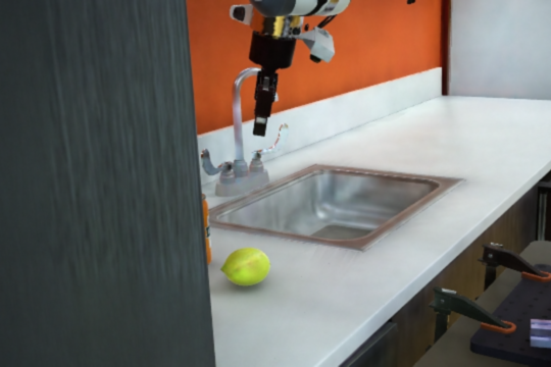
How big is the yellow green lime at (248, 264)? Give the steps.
Actual size ≈ 5.8 cm
Endpoints: (231, 282), (262, 251)
Size in the image = √((262 − 231)² + (282 − 251)²) = 44 px
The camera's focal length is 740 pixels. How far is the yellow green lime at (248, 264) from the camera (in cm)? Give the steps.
Distance = focal length × actual size / size in the image = 740 × 5.8 / 44 = 97.5 cm
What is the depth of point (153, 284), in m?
0.535
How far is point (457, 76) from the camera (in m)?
2.705
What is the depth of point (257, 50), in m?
1.219
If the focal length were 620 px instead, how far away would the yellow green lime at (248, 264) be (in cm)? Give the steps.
Distance = focal length × actual size / size in the image = 620 × 5.8 / 44 = 81.7 cm
